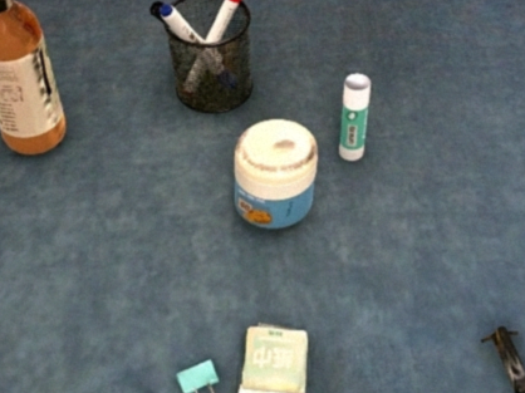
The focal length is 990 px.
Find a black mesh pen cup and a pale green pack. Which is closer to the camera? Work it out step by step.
Black mesh pen cup: pixel (222, 98), depth ≈ 105.9 cm
Pale green pack: pixel (280, 373), depth ≈ 81.0 cm
Compare the depths: 81.0 < 105.9
Answer: pale green pack
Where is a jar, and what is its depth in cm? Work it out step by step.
Position in the image: (274, 212)
Edges: (234, 202), (311, 206)
Span in pixels = √((311 − 234)² + (206 − 202)²) = 77 px
True span ≈ 7.3 cm
Depth = focal length × true span / span in pixels = 990 × 7.3 / 77 = 93.9 cm
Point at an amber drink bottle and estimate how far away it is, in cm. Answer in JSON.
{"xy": [30, 91], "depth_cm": 95.1}
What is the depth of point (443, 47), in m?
1.10
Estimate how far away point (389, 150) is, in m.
1.00
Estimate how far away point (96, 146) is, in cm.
102.5
